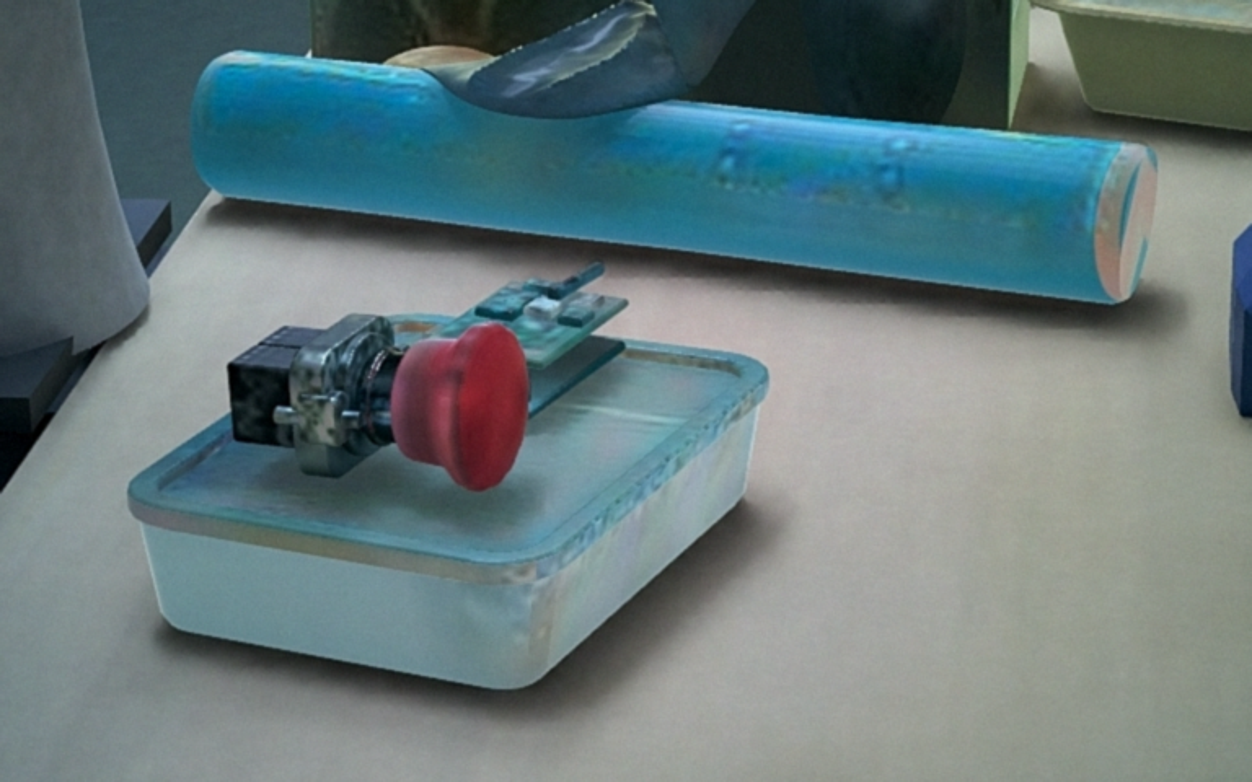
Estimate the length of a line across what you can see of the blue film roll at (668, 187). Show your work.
Actual size ≈ 4.4 cm
Edges: (662, 247), (679, 101)
Size in the image = √((679 − 662)² + (247 − 101)²) = 147 px
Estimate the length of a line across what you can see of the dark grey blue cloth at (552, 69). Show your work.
Actual size ≈ 8.8 cm
Edges: (448, 90), (731, 33)
Size in the image = √((731 − 448)² + (90 − 33)²) = 289 px
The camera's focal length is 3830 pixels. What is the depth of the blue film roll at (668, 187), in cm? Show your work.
Depth = focal length × actual size ÷ size in the image = 3830 × 4.4 ÷ 147 = 114.6 cm
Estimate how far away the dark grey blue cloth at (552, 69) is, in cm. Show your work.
Depth = focal length × actual size ÷ size in the image = 3830 × 8.8 ÷ 289 = 116.6 cm
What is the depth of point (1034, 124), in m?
1.27
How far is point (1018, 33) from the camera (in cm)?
127.5
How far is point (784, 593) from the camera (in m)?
0.91
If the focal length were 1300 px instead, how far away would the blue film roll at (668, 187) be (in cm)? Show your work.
Depth = focal length × actual size ÷ size in the image = 1300 × 4.4 ÷ 147 = 38.9 cm
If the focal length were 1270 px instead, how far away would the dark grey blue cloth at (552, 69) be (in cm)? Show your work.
Depth = focal length × actual size ÷ size in the image = 1270 × 8.8 ÷ 289 = 38.7 cm
